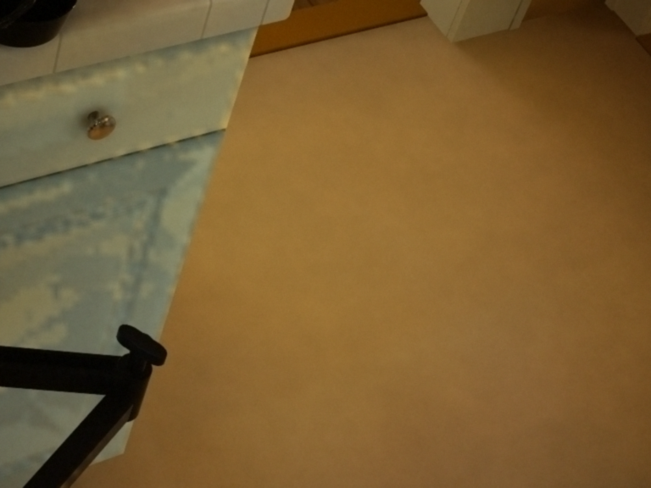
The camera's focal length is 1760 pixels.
how far between the surface at x=642, y=226 and the surface at x=577, y=136
0.21 m
how far between the surface at x=142, y=329 and the surface at x=306, y=97
0.98 m
how far between the surface at x=295, y=257 and the surface at x=525, y=113
0.59 m
Depth to the surface at x=642, y=226, please.
2.97 m
